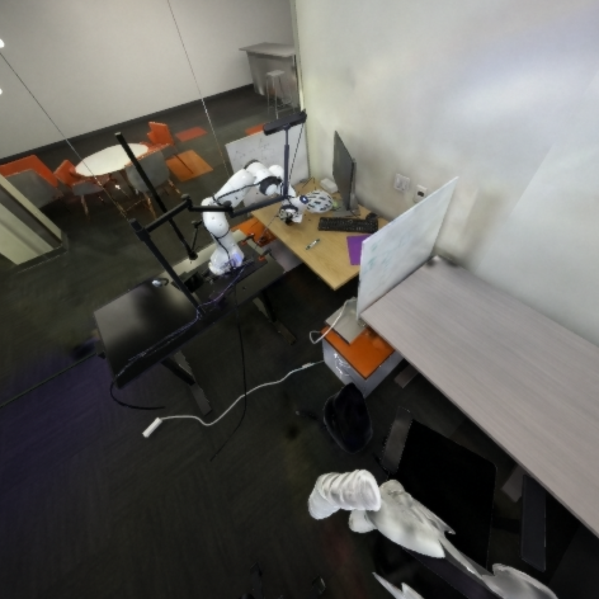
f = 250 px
Q: Let me know the depth of the black keyboard at <361, 227>. I need it in metres.
A: 1.83 m
Q: Let me know the depth of the black monitor at <344, 171>. I need it in metres.
A: 1.64 m
Q: Let me know the depth of the white jacket at <397, 510>. I need it in metres.
A: 0.81 m
Q: Let me know the depth of the spot at <334, 387>. I need it in metres.
A: 2.03 m
Q: Let me know the depth of the spot at <270, 357>. I need it in metres.
A: 2.23 m
Q: Let me know the depth of the spot at <279, 424>. I need it in metres.
A: 1.94 m
Q: What distance is there between the black keyboard at <361, 227> and the white jacket at <397, 510>? I need it in metres.
A: 1.55 m
